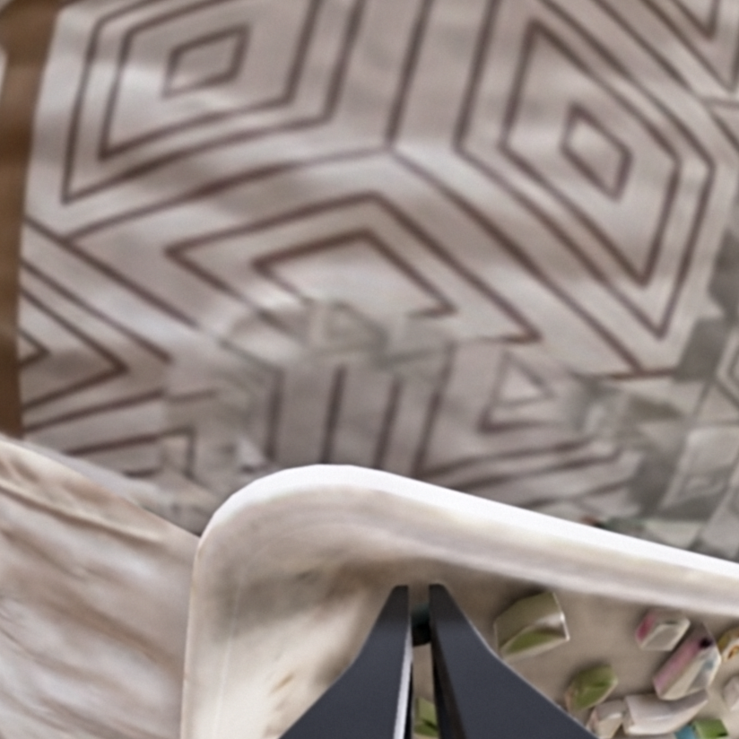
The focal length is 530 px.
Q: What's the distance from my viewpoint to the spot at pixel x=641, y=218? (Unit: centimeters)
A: 8.8 centimetres
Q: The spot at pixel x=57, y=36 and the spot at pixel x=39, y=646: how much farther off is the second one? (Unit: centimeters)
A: 5.1 centimetres
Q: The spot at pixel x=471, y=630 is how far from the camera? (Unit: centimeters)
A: 7.8 centimetres
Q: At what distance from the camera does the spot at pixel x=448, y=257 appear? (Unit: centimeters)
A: 9.2 centimetres
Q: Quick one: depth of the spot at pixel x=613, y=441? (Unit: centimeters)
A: 10.2 centimetres
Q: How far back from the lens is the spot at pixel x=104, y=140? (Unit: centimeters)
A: 8.6 centimetres
